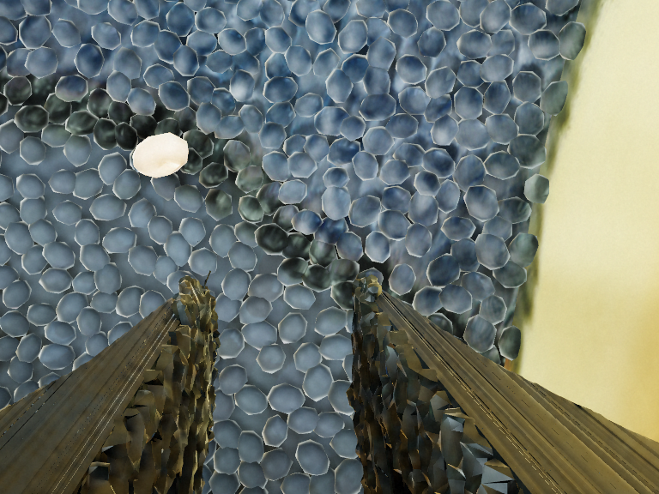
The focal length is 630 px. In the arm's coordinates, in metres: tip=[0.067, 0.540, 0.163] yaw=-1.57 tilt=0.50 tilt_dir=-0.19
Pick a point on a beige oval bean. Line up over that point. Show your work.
Beige oval bean: pixel (160, 163)
Going straight down, the gripper lands at: (246, 274)
Offset right in the image ≈ -0.023 m
Offset up in the image ≈ 0.030 m
Image right, in the arm's axes = (cos(yaw), sin(yaw)) = (cos(-1.57), sin(-1.57)) = (0.001, -1.000)
Image up, in the arm's axes = (-sin(yaw), cos(yaw)) = (1.000, 0.001)
Move = offset right × image right + offset up × image up = -0.023 × (0.001, -1.000) + 0.030 × (1.000, 0.001) = (0.030, 0.023) m
Target = tip + move = (0.067, 0.540) + (0.030, 0.023) = (0.097, 0.563) m
Length of the move = √(0.030² + 0.023²) = 0.038 m
Lined up already (within 0.02 m)? 0.038 ≥ 0.02, so no
